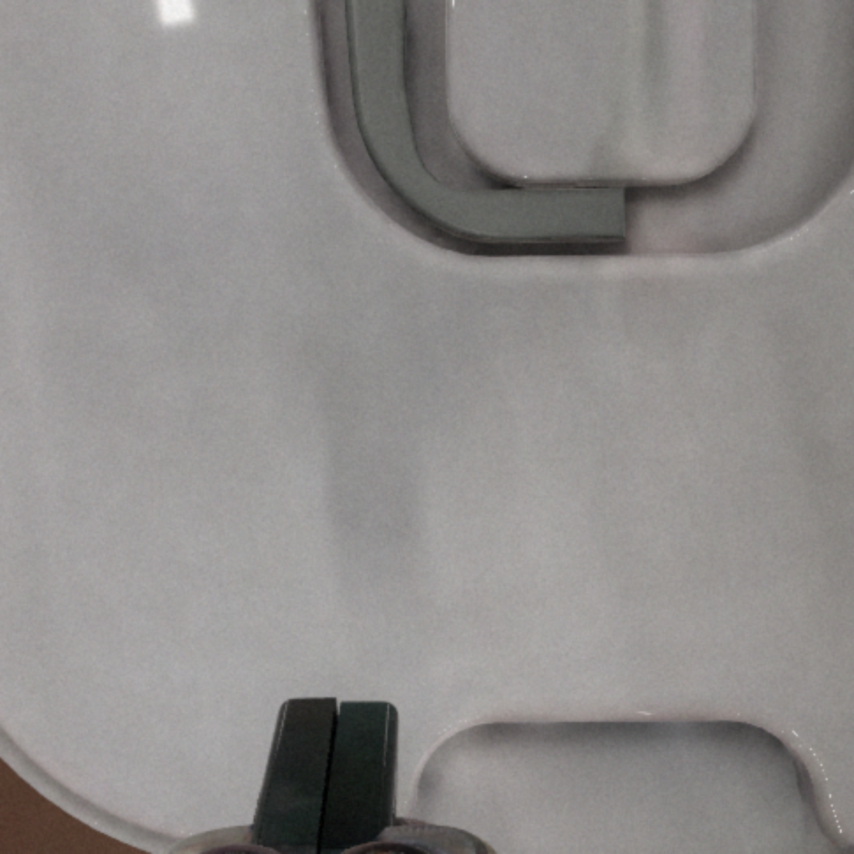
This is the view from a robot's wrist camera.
To face the surface at (386, 32) head-on, the hand should translate 0.5 centimetres to the right and 10.2 centimetres up.
You point straight at the surface at (416, 615) after moving 1.0 centimetres to the right and 0.7 centimetres up.
